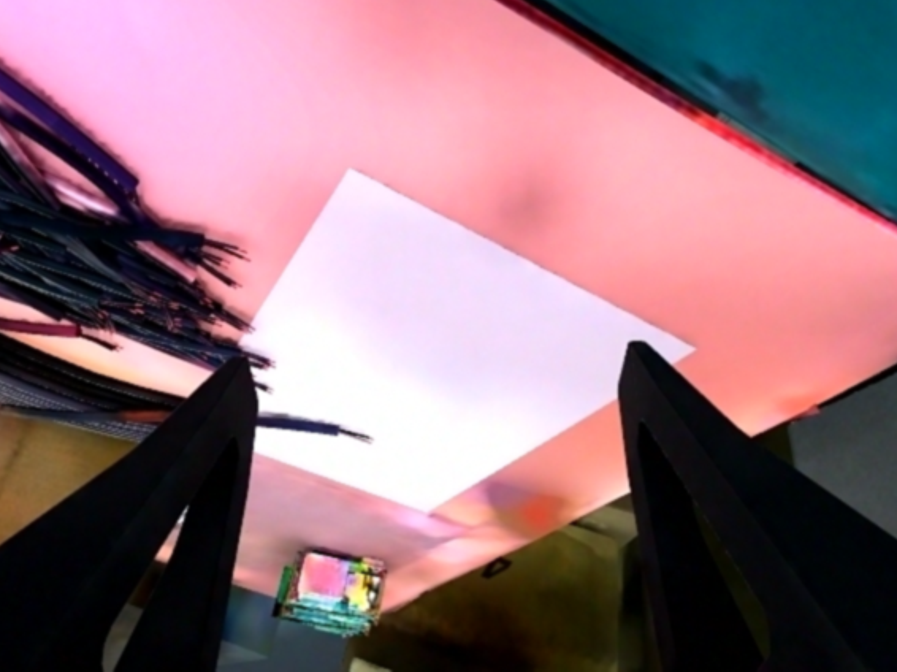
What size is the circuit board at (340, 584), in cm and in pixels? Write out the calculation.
Physical size ≈ 8.9 cm
Endpoints: (291, 574), (383, 593)
Size in the image = √((383 − 291)² + (593 − 574)²) = 94 px
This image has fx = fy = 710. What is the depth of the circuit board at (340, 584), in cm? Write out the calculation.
Depth = focal length × physical size / size in the image = 710 × 8.9 / 94 = 67.2 cm
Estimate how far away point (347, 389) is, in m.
0.443
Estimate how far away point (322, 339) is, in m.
0.406
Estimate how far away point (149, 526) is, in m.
0.093
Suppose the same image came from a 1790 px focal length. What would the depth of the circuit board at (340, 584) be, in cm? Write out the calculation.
Depth = focal length × physical size / size in the image = 1790 × 8.9 / 94 = 169.5 cm
